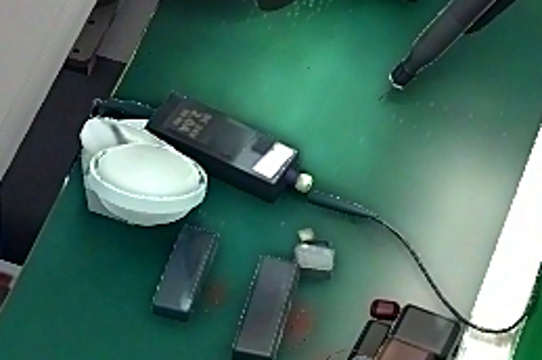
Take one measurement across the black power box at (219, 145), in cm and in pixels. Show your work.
Real span ≈ 16.2 cm
Endpoints: (155, 113), (309, 190)
Span in the image = sqrt((309 - 155)^2 + (190 - 113)^2) = 172 px
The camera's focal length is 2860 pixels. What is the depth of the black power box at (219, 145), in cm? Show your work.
Distance = focal length * real span / span in the image = 2860 * 16.2 / 172 = 269.4 cm
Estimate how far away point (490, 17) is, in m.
2.701
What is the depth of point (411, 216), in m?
2.659
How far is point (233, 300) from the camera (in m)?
2.570
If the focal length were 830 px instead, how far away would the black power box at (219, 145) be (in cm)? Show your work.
Distance = focal length * real span / span in the image = 830 * 16.2 / 172 = 78.2 cm
